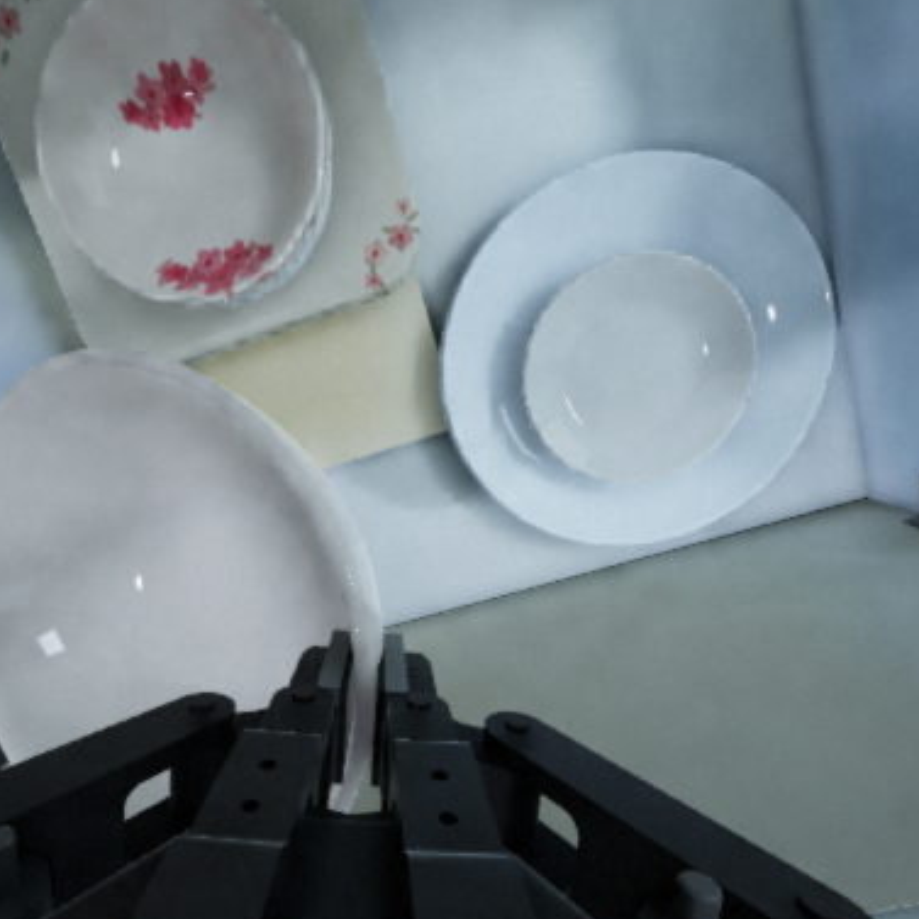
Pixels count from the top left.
Give your best guess for how wide the small white plate at column 632, row 403 is. [cm] Answer: 15 cm
If I'm looking through this camera, how far away is the small white plate at column 632, row 403 in cm? Answer: 41 cm
